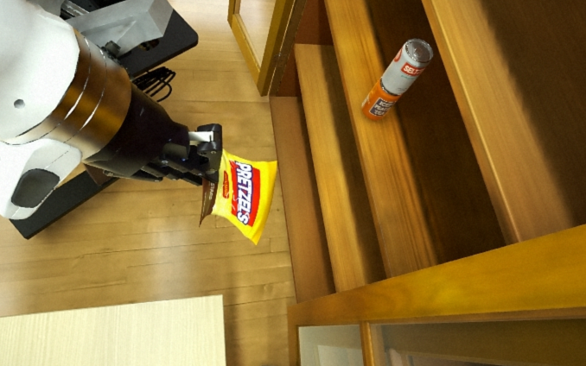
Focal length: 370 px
Question: the camera and the orange drink can at 383,98 less than 200 cm apart?
Answer: Yep.

Question: Find which of the yellow snack packet at 242,195 and the seltzer can at 406,63 lies farther from the camera. Use a full sentence.
Answer: In this photo, of the yellow snack packet at 242,195 and the seltzer can at 406,63, the more distant one is the seltzer can.

Question: Between the point at 11,10 and the point at 195,15, which is at greater depth? Use a full sentence.
Answer: Out of the point at 11,10 and the point at 195,15, the one further from the camera is the point at 195,15.

Question: Which lies at a shorter distance from the camera: the point at 72,232 or the point at 200,73? Use a full sentence.
Answer: For the point at 72,232 versus the point at 200,73, closer to the camera is the point at 72,232.

Question: How much distance separates the camera from the point at 574,242? Use a full sentence.
Answer: Relative to the camera, the point at 574,242 sits at a depth of 28.7 cm.

